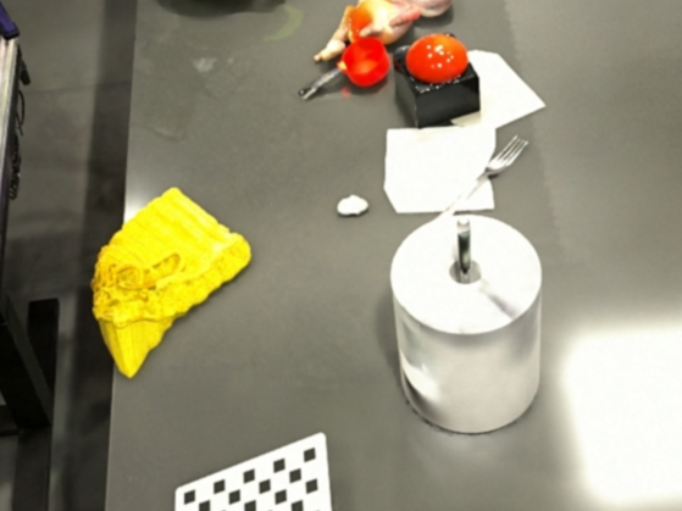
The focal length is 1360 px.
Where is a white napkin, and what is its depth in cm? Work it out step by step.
Location: (426, 171)
Opposite edges: (385, 168), (484, 168)
Size in the image = 484 - 385 = 99 px
Actual size ≈ 14.1 cm
Distance from the camera = focal length * actual size / size in the image = 1360 * 14.1 / 99 = 193.7 cm
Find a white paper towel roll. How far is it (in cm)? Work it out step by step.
Location: (463, 338)
Opposite edges: (395, 324), (540, 324)
Size in the image = 540 - 395 = 145 px
Actual size ≈ 16.6 cm
Distance from the camera = focal length * actual size / size in the image = 1360 * 16.6 / 145 = 155.7 cm
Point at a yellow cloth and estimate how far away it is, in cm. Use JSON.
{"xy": [128, 299], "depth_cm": 177.4}
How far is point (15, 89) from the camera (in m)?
2.307
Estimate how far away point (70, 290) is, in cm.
302.7
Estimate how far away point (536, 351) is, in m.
1.604
